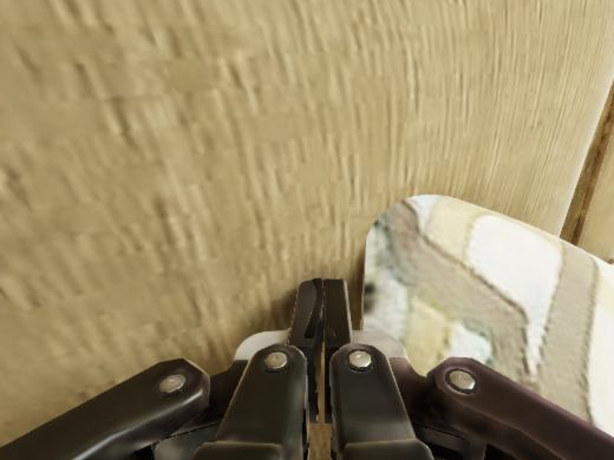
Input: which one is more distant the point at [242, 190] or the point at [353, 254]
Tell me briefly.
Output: The point at [353, 254], by depth.
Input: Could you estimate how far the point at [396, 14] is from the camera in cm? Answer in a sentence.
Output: The camera is 9.1 centimeters from the point at [396, 14].
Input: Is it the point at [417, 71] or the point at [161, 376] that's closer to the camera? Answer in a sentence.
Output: Pretty sure it's the point at [161, 376].
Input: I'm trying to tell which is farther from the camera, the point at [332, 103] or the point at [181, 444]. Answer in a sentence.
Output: I'd go with the point at [332, 103].
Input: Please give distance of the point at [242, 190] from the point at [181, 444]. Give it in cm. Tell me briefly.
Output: ~5.3 centimeters
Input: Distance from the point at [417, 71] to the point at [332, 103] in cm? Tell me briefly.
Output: ~3.0 centimeters
